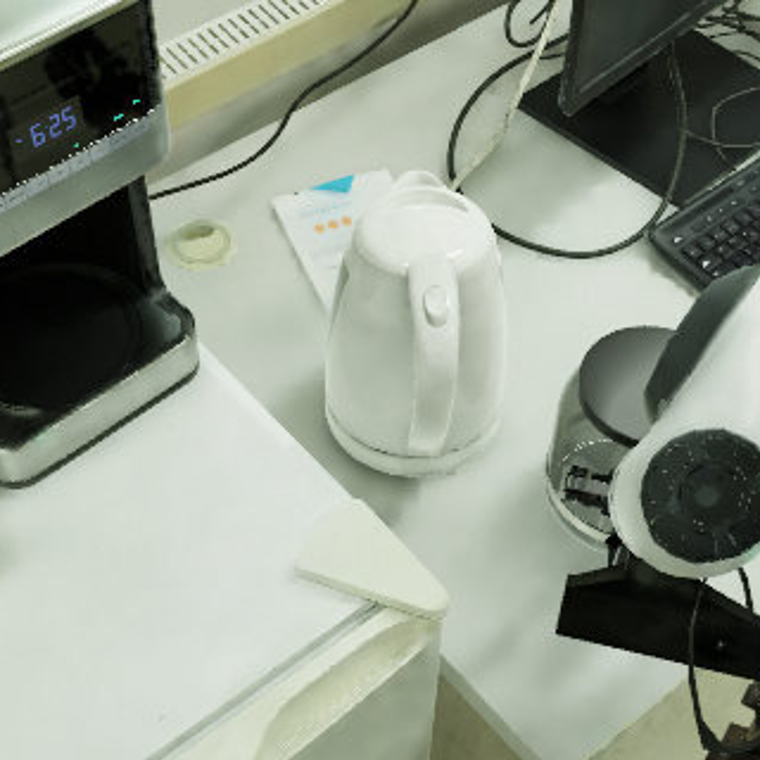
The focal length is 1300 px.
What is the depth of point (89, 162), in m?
0.834
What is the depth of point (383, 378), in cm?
107.1
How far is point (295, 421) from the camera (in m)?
1.202
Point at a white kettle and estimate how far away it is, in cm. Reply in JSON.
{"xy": [433, 324], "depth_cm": 97.4}
